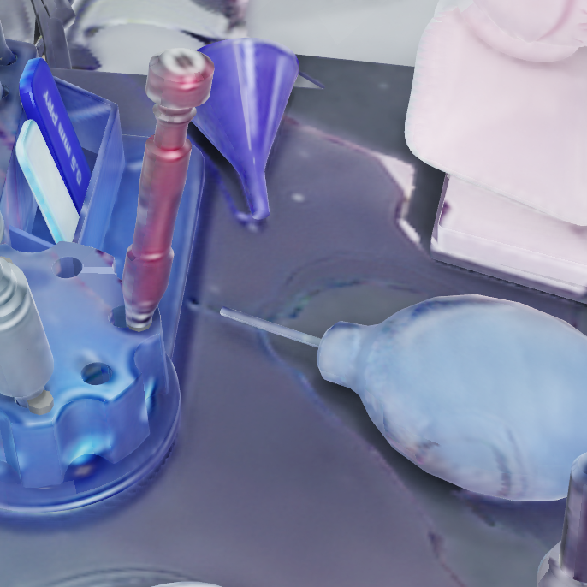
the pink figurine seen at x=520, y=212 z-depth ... 923 mm
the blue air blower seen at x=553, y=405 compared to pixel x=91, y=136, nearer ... the blue air blower seen at x=553, y=405
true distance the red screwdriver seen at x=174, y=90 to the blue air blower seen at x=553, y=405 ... 134 mm
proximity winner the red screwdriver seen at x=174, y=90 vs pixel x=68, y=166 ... the red screwdriver seen at x=174, y=90
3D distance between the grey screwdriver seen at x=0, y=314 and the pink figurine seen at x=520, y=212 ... 196 mm
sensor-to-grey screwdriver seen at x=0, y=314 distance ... 790 mm
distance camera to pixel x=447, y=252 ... 925 mm
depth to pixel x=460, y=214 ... 923 mm
